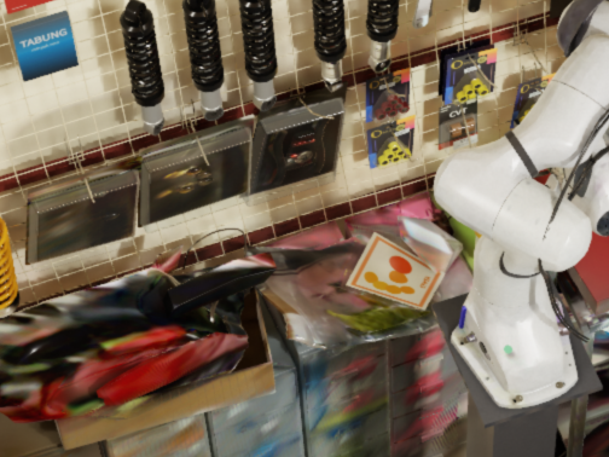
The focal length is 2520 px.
(1) How far does the spot at pixel (148, 296) lie from the point of view of this shot, in cm?
Solution: 434 centimetres
(2) How far does the large black pack at (175, 162) lie from the point of view of this shot, in cm?
Solution: 416 centimetres
(3) How far does the spot at pixel (534, 223) lie from the point of view of this shot, in cm?
Solution: 368 centimetres
(4) How far does the spot at pixel (170, 308) lie from the point of view of this shot, in cm?
Solution: 431 centimetres
(5) How far does the spot at pixel (439, 341) lie from the point of view of this shot, in cm?
Solution: 464 centimetres
(6) How far does the spot at pixel (22, 56) lie from the point of view of this shot, in cm?
Solution: 386 centimetres
(7) how far between the large black pack at (175, 162) and the spot at pixel (170, 308)
Give it in cm.
Solution: 29 centimetres
(8) is the camera less than 300 centimetres away from the spot at pixel (28, 410)
Yes or no?
Solution: no
